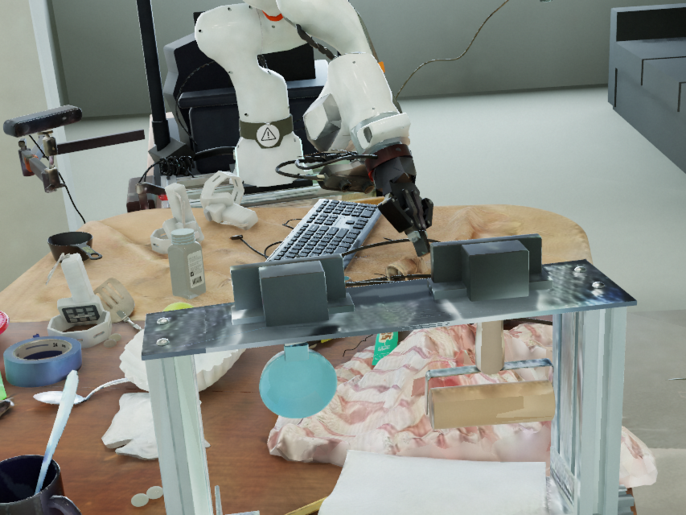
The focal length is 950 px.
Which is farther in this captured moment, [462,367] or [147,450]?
[147,450]

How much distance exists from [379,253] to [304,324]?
879 mm

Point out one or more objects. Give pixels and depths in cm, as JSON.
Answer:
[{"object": "utensil", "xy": [54, 438], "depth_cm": 95.9}, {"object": "hanging wooden bar", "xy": [445, 409], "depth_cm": 88.3}, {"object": "light grey plastic gadget", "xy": [81, 288], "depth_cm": 143.9}]

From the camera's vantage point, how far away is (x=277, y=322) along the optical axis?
0.82 meters

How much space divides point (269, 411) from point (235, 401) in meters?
0.06

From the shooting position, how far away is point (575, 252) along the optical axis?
164.2 cm

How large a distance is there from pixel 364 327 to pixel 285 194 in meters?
1.30

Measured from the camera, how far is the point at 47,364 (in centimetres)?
131.2

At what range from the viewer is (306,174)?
84.63 inches

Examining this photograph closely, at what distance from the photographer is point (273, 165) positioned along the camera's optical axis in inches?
82.01

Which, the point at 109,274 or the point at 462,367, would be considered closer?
the point at 462,367

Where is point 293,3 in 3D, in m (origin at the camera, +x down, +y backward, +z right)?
(-0.426, -1.601, -0.082)

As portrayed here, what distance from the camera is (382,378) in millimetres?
1182

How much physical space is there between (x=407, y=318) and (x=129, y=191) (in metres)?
1.48

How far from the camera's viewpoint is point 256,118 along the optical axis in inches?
80.93

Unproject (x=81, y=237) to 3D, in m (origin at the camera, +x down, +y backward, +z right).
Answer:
(-0.037, -1.803, -0.497)

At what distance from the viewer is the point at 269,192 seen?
6.872ft

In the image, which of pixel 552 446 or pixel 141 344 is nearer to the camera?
pixel 552 446
